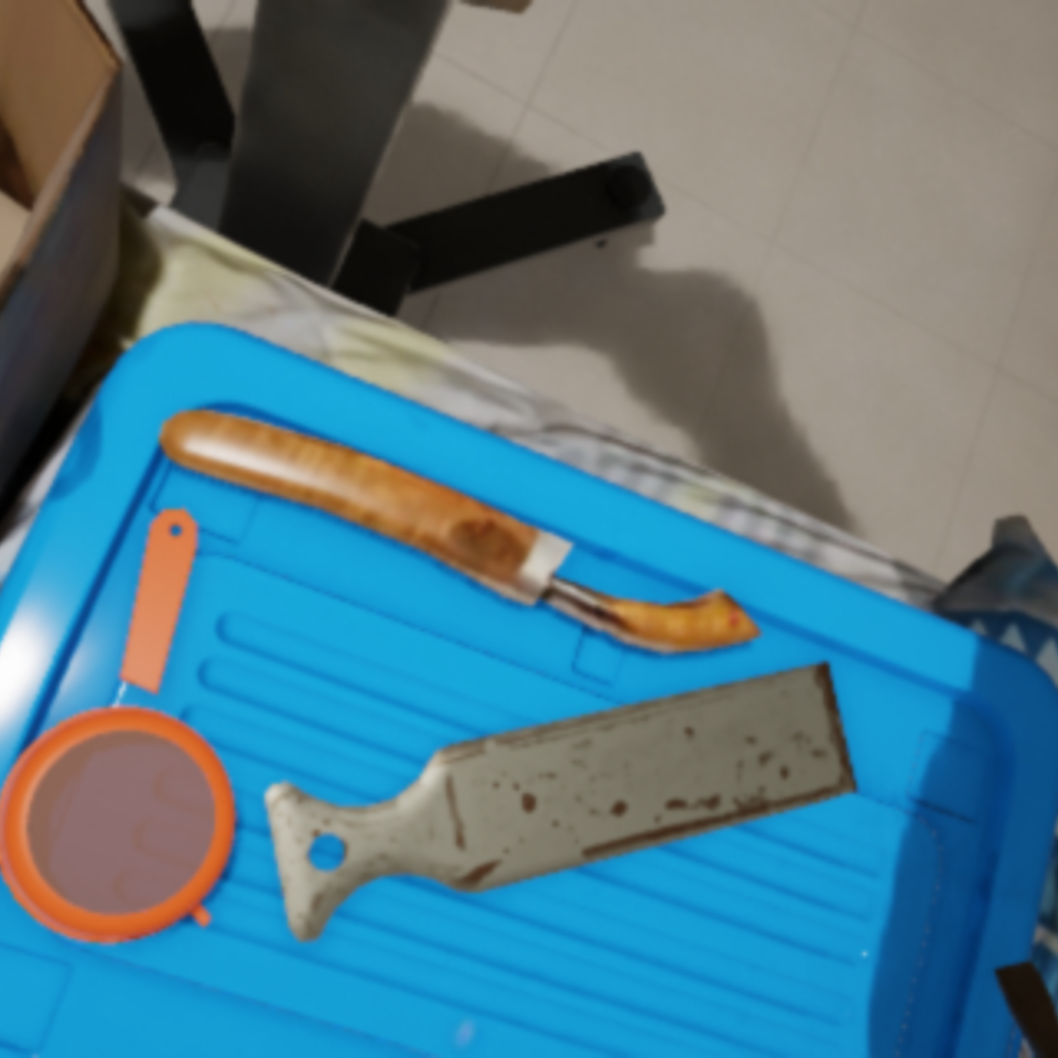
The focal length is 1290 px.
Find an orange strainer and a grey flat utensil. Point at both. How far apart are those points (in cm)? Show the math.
Orange strainer: at (137, 811), depth ≈ 68.7 cm
Grey flat utensil: at (732, 755), depth ≈ 84.5 cm
Gap in the image plane ≈ 34.3 cm
Depth gap = 84.5 - 68.7 = 15.8 cm
Straight-line distance = √(gap in the image plane² + depth gap²) = √(34.3² + 15.8²) = 37.8 cm
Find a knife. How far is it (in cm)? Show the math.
Location: (256, 451)
Edge pixels: (166, 423), (740, 641)
Size in the image = √((740 - 166)² + (641 - 423)²) = 614 px
Real size ≈ 38.3 cm
Depth = focal length × real size / size in the image = 1290 × 38.3 / 614 = 80.5 cm
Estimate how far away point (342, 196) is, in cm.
108.1
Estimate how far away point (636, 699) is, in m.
0.844
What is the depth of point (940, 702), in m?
0.905
